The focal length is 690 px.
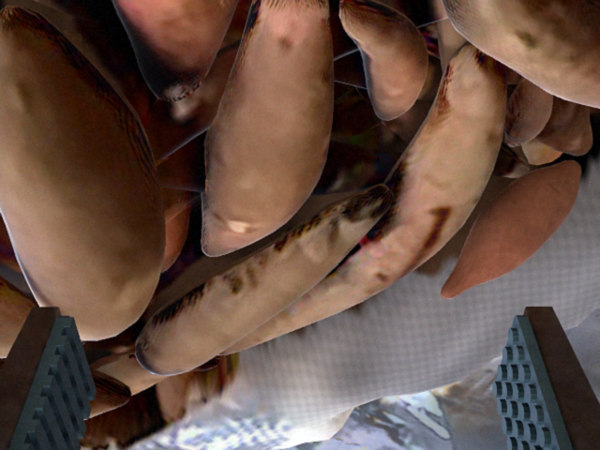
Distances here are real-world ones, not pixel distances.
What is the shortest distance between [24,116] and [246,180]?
0.060 meters

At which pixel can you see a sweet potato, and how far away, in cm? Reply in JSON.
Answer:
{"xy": [269, 119], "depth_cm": 17.0}

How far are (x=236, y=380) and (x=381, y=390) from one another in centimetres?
5.5

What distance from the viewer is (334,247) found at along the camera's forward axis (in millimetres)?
207

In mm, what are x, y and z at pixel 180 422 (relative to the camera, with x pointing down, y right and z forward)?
(74, -45, 258)

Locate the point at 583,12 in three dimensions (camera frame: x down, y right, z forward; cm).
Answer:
(-4.6, 6.2, 15.0)

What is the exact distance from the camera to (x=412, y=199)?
0.666 ft

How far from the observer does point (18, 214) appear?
15.7cm

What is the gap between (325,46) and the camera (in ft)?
0.528

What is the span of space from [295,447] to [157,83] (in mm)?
285

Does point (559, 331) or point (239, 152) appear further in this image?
point (239, 152)

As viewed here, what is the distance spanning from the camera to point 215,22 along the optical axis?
6.19 inches

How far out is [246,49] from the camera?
16.2 centimetres

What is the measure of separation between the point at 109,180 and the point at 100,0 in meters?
0.048

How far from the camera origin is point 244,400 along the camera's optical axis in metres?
0.253

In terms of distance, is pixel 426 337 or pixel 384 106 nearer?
pixel 384 106

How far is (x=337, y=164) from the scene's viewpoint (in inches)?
8.39

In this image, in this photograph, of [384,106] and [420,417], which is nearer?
[384,106]
